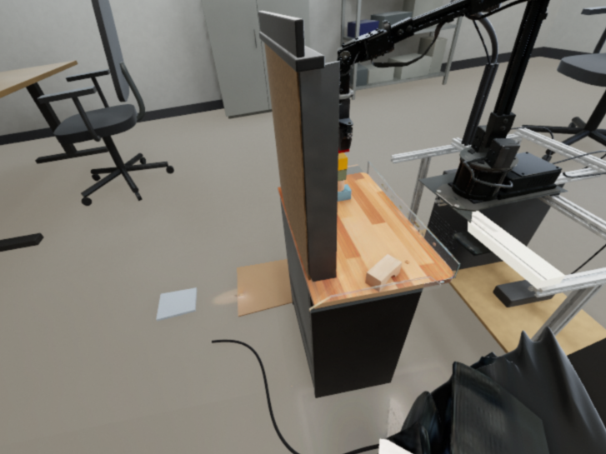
**21 cm — is the natural wood arch block @ [385, 264] closer than that to the camera?**
no

**What distance is the point at [486, 204] from the camera at?**
around 65.9 cm

**which of the point at [131, 126] and the point at [500, 175] does the camera see from farther away**
the point at [131, 126]

**Quick one: depth of the point at [469, 241]?**
around 63.9 cm

